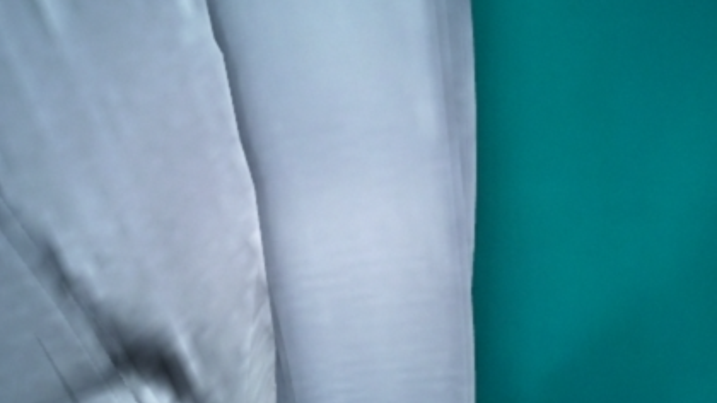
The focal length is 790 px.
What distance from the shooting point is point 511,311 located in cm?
9.9

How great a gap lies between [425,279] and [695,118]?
3.4cm

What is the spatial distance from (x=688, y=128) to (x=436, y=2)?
3.4cm

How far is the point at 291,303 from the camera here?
88 millimetres

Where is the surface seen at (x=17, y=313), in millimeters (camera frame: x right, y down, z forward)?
(-28, 9, 64)

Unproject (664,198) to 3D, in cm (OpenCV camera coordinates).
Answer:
(3.5, 0.0, 9.1)

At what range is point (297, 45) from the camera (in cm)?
7.4

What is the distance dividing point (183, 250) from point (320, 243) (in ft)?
0.054

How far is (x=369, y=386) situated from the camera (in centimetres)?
9.5

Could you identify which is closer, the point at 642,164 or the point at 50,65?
the point at 50,65

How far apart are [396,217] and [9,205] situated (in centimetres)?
3.7

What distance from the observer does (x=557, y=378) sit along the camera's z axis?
105 millimetres

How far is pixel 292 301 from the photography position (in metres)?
0.088

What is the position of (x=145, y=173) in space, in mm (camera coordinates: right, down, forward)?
(-18, -2, 69)

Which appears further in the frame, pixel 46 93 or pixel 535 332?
pixel 535 332

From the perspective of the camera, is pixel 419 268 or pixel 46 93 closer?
pixel 46 93

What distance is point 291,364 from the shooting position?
0.093 metres

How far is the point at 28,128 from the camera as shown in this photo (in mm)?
62

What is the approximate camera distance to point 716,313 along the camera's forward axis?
0.324ft

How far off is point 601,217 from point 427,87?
30mm
